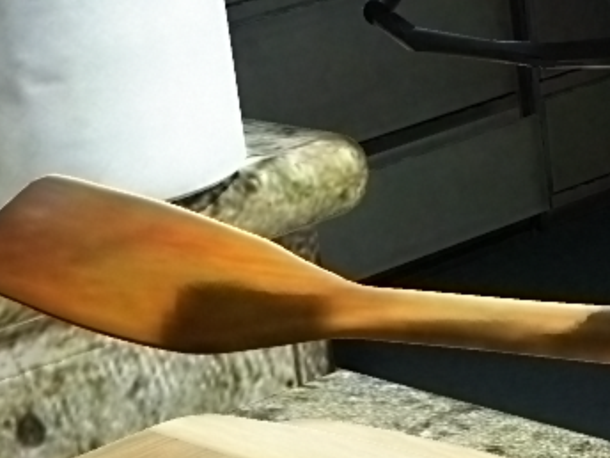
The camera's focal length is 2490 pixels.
pixel (70, 181) distance from viewpoint - 83.7cm
the wooden spatula seen at (158, 277) distance to camera - 79.9cm
pixel (70, 334) depth from viewpoint - 107.7cm
